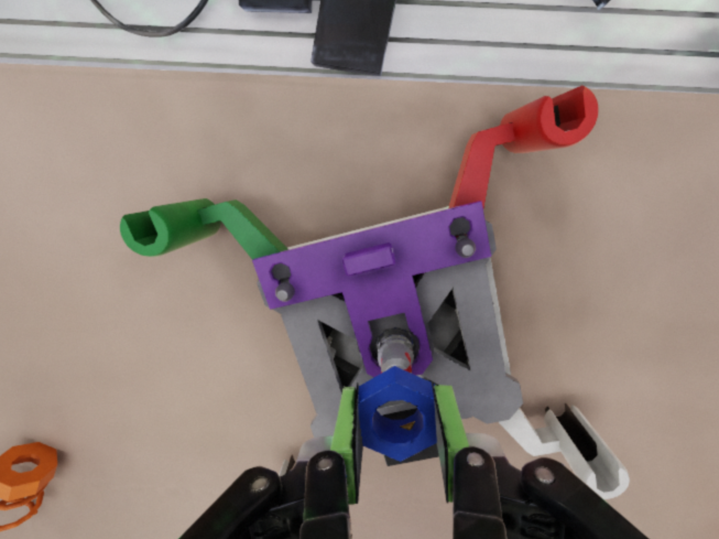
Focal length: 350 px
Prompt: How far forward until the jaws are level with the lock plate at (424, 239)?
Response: 51 mm along the approach axis.

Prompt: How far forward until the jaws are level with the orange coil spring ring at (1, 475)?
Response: 67 mm along the approach axis.

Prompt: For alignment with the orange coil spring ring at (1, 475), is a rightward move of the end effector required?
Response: No

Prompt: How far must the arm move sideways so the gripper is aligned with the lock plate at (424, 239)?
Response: About 15 mm right, I think.

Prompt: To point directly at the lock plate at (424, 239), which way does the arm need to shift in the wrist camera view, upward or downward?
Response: Direction: up.

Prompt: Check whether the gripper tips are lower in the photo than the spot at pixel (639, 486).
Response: No.

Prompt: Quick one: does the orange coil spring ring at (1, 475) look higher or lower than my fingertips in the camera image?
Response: In the camera image, the orange coil spring ring at (1, 475) appears lower than the fingertips.

